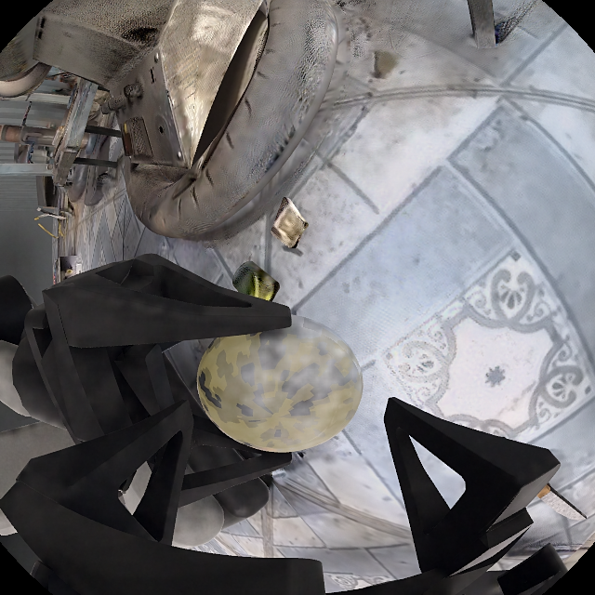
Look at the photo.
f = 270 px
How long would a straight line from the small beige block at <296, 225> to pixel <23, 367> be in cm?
24.8
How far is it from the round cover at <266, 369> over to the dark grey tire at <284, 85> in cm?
22.9
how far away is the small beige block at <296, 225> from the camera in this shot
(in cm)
25.7
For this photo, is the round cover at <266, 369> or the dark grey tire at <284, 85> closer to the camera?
round cover
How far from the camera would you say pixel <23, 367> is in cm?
7.7
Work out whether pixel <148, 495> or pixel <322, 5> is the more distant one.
pixel <322, 5>
